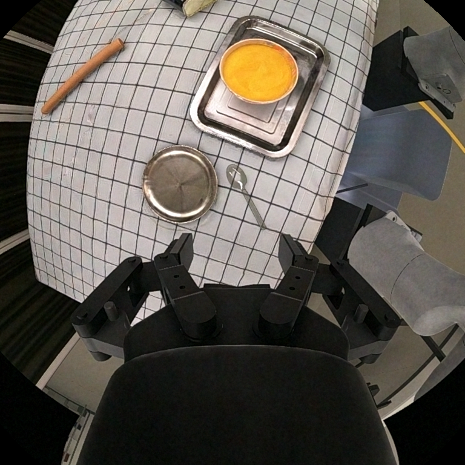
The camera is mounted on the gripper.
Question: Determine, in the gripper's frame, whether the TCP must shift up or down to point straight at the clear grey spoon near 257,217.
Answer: down

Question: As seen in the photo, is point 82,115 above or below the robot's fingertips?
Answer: above

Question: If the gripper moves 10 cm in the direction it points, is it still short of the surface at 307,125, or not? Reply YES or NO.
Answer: YES

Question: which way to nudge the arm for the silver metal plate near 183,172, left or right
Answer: left

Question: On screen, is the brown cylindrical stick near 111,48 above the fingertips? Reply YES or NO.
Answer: YES

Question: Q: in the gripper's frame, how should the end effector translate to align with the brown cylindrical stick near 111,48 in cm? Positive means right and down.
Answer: [-23.7, -30.9]

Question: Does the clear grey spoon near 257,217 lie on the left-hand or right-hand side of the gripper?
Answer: right

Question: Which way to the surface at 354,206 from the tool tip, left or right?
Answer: right

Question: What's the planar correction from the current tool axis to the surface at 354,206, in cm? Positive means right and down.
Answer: [25.8, 2.3]

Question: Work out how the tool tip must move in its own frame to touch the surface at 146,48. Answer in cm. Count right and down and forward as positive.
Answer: [-16.7, -29.6, 22.0]

